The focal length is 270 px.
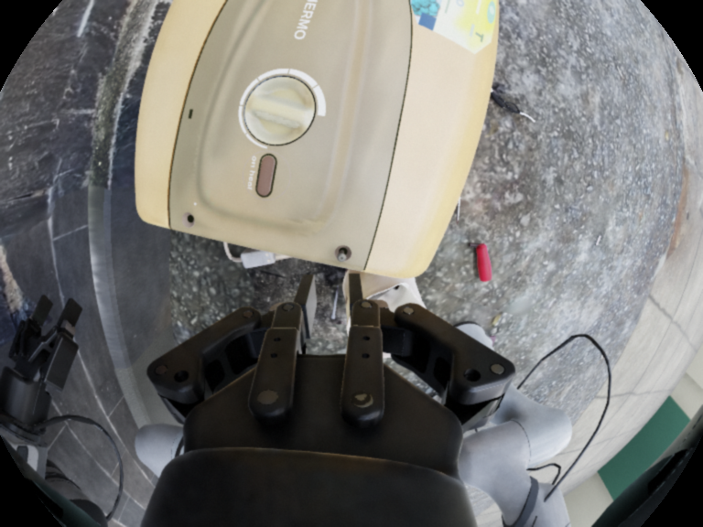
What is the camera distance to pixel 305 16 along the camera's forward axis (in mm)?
137

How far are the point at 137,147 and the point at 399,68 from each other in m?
0.24

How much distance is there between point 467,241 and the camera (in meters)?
0.58

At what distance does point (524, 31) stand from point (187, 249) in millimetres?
996

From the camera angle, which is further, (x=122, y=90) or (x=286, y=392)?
(x=122, y=90)

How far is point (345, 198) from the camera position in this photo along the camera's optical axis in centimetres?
20.0

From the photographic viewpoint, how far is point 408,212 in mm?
208

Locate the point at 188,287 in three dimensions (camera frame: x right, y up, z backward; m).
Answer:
(-0.424, -0.063, -0.611)

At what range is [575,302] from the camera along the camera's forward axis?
668 millimetres

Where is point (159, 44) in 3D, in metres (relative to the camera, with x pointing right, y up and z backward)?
(-0.175, 0.201, -0.142)

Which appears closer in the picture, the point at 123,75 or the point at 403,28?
the point at 403,28

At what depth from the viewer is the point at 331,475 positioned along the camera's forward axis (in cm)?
2.9

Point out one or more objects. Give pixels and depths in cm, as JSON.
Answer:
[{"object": "yellow heater", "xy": [420, 163], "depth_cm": 19.3}]

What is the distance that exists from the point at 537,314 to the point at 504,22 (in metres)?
0.81

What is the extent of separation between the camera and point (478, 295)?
639mm

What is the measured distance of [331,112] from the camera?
16.8cm

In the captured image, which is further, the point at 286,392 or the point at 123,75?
the point at 123,75

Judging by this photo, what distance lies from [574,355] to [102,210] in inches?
57.20
